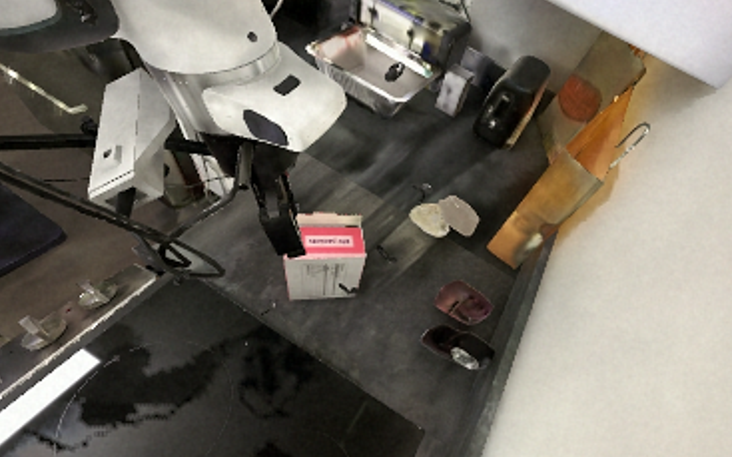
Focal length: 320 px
<question>Can you tell me which is farther away, pixel (276, 84) or the boxy metallic appliance located at (403, 24)?</question>
<answer>The boxy metallic appliance located at (403, 24)</answer>
<question>The stove knob located at (48, 332) is less than 37 cm from camera, true?</question>
<answer>Nope</answer>
<question>Identify the one closer to the camera: the black toaster located at (529, 84) or the dark red rounded container located at (459, 296).</question>
<answer>The dark red rounded container</answer>
<question>How far does the dark rounded block located at (439, 340) lie from the point of view of this shot, in centimeters?</question>
<answer>54.4 cm</answer>
<question>Tell me by how much pixel (326, 334) is farther from the camera than pixel (677, 220). Answer in centimeters.</question>
<answer>29.8 cm</answer>
<question>I need to know if pixel (232, 58) is closer than 10 cm to the camera.</question>
<answer>Nope</answer>
